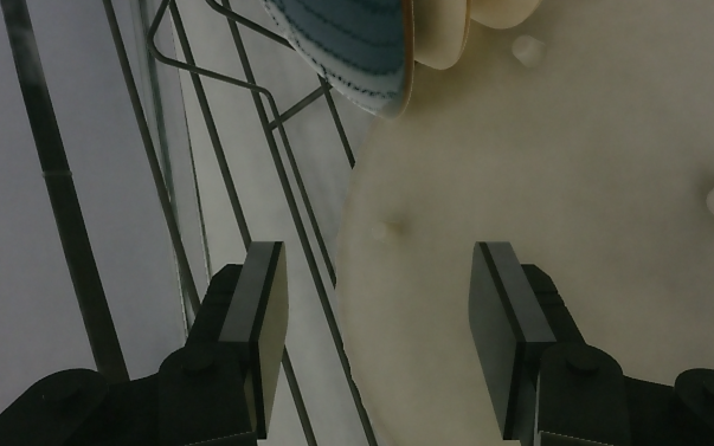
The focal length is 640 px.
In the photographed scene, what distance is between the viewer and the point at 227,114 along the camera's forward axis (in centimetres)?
34.8

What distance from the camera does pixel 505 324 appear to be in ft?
0.367

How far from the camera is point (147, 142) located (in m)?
0.257

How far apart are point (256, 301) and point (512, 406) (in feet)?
0.159

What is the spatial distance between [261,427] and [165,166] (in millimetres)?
335

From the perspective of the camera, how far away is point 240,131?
34.2 centimetres

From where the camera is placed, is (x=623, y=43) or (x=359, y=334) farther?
(x=359, y=334)

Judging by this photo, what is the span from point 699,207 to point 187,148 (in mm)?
320

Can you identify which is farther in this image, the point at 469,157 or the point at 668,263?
the point at 469,157

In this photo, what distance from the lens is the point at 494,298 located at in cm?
12.0

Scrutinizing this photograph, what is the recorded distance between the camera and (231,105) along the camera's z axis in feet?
1.133

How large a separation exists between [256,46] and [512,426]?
0.869ft

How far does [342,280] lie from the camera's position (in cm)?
23.7

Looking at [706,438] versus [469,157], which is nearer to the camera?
[706,438]

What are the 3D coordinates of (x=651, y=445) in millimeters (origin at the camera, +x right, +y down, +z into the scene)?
(43, 32, 92)

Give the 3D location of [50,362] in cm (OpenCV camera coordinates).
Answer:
(-19.1, 8.7, 39.7)

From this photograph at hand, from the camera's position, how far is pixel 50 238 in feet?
1.346

